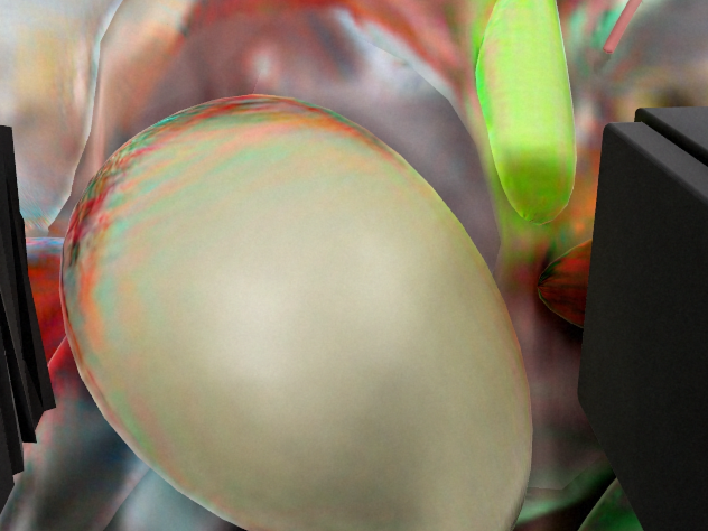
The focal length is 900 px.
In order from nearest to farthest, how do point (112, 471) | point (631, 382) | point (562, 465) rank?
point (631, 382)
point (562, 465)
point (112, 471)

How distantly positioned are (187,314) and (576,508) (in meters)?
0.046

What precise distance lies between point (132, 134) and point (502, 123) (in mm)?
43

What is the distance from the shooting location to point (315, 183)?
0.274ft

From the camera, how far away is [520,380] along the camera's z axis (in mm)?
87

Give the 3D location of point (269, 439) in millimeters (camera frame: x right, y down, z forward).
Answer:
(-7, 15, 77)

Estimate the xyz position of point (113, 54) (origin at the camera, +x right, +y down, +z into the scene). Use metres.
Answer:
(-0.038, -0.034, 0.142)

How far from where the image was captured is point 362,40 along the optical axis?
0.099 meters

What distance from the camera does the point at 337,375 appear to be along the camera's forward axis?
78mm

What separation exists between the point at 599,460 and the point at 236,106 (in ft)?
0.169

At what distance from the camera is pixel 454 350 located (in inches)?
3.25

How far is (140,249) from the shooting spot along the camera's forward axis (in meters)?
0.080

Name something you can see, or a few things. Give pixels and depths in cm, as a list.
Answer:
- lime green teardrop trinket [543,137]: 10.1 cm
- cream egg-shaped trinket [236,382]: 7.7 cm

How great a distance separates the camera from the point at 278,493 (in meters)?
0.077

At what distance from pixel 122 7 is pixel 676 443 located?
0.129 meters

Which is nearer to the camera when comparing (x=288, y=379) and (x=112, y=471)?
(x=288, y=379)

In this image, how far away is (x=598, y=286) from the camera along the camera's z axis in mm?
79

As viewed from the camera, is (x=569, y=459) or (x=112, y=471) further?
(x=112, y=471)
